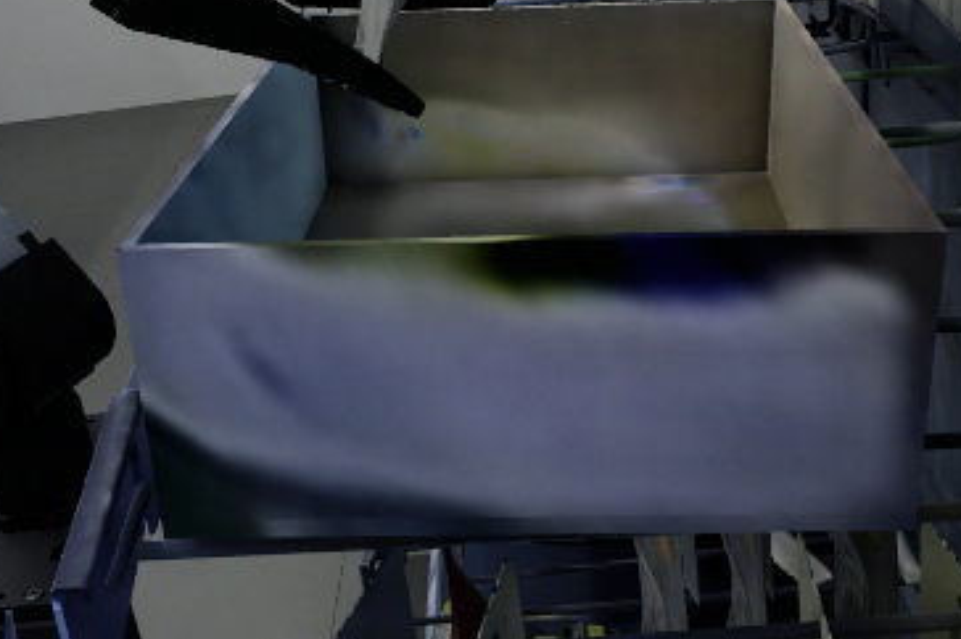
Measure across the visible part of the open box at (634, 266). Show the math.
Physical span ~ 16.9 cm
Opposite edges: (118, 272), (944, 263)
Span in the image = sqrt((944 - 118)**2 + (272 - 263)**2) = 826 px
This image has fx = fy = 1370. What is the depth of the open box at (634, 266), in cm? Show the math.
Depth = focal length * physical span / span in the image = 1370 * 16.9 / 826 = 28.0 cm
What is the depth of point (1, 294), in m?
0.693
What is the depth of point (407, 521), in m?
0.309
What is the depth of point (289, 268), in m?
0.284
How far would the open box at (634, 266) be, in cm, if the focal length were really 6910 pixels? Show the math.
Depth = focal length * physical span / span in the image = 6910 * 16.9 / 826 = 141.4 cm
